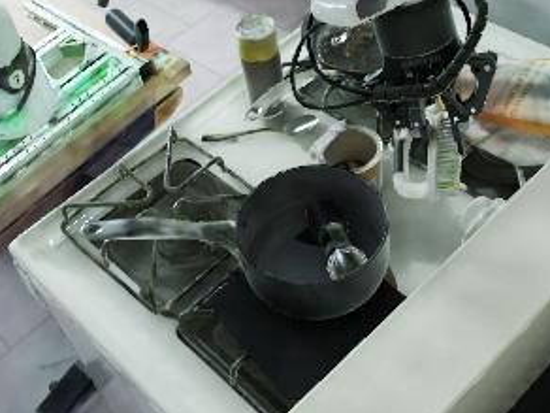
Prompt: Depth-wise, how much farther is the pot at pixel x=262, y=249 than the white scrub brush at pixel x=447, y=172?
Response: 13.1cm.

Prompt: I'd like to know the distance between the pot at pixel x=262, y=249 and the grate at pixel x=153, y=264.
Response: 13.9cm.

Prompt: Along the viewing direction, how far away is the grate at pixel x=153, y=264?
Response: 95.0cm.

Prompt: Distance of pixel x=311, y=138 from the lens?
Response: 111.3cm.

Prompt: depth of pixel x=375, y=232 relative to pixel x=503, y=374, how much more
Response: 29.0cm.

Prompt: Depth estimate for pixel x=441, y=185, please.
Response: 79.3cm.

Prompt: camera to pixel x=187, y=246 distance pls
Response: 101.2cm.

